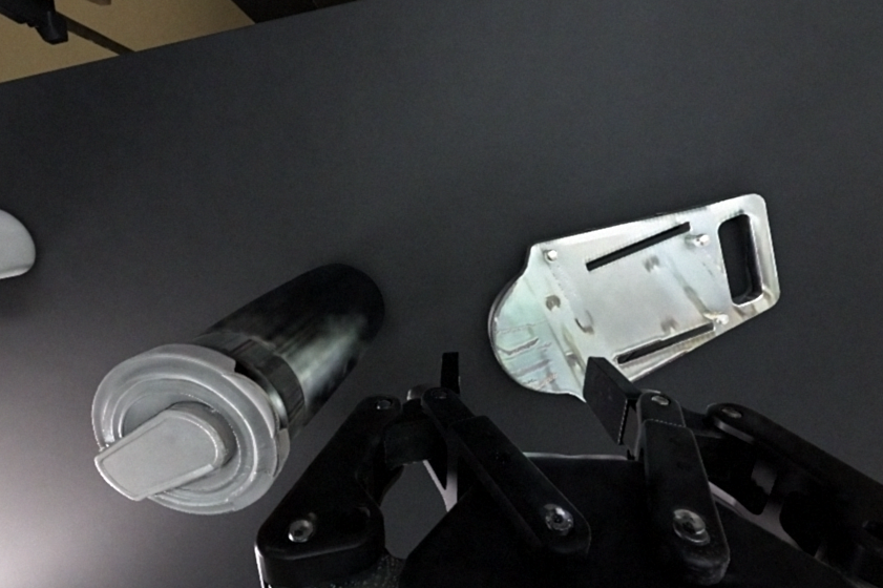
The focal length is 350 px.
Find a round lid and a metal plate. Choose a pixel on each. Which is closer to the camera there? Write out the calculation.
Round lid: pixel (234, 448), depth ~ 16.1 cm
Metal plate: pixel (684, 265), depth ~ 34.1 cm
Depths: 16.1 < 34.1
Answer: round lid
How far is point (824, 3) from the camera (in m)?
0.292
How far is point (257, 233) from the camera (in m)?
0.363
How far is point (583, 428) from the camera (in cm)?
42.2
